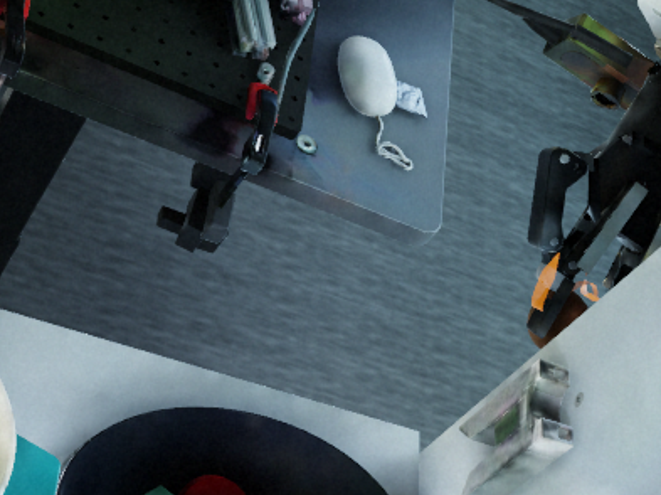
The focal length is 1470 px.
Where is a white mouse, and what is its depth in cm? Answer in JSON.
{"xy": [360, 59], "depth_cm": 137.2}
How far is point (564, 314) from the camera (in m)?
0.857
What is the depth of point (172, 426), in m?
0.740
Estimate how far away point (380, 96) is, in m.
1.368
